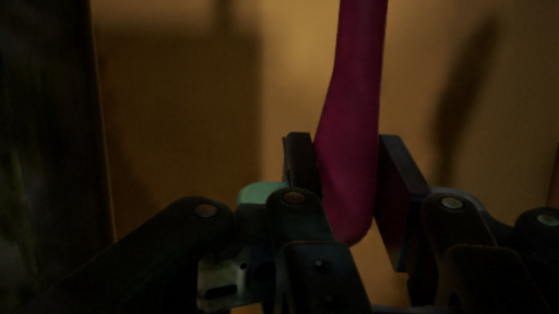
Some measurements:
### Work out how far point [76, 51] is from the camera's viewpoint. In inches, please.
7.7

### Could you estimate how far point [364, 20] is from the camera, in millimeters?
150

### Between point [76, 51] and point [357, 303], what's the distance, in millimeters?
143

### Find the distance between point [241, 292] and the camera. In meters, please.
0.125

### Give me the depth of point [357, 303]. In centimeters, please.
9.0

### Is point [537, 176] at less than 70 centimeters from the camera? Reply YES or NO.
YES

